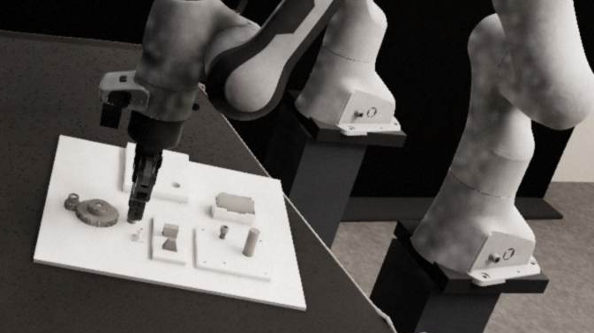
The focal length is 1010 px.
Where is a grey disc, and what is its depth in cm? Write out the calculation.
Position in the image: (97, 216)
Opposite edges: (76, 208), (118, 217)
Size in pixels = √((118 - 76)² + (217 - 208)²) = 43 px
Physical size ≈ 6.2 cm
Distance from the camera = focal length × physical size / size in pixels = 1010 × 6.2 / 43 = 145.6 cm
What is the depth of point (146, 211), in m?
1.538
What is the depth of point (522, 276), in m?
1.641
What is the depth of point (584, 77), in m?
1.402
